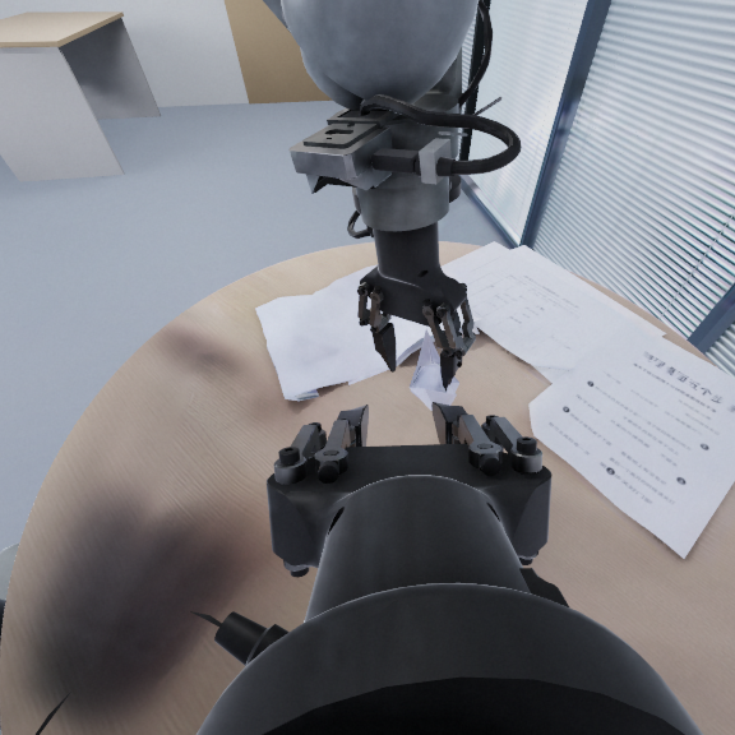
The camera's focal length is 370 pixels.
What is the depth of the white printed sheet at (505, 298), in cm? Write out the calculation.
True size ≈ 28.6 cm
Opposite edges: (445, 264), (594, 349)
Apparent size = √((594 - 445)² + (349 - 264)²) = 172 px
Depth = focal length × true size / apparent size = 370 × 28.6 / 172 = 61.5 cm
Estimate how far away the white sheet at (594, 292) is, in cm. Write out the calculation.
True size ≈ 29.0 cm
Opposite edges: (517, 247), (665, 334)
Apparent size = √((665 - 517)² + (334 - 247)²) = 172 px
Depth = focal length × true size / apparent size = 370 × 29.0 / 172 = 62.4 cm
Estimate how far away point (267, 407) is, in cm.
45.5
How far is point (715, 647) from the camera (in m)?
0.30
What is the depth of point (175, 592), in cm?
32.4
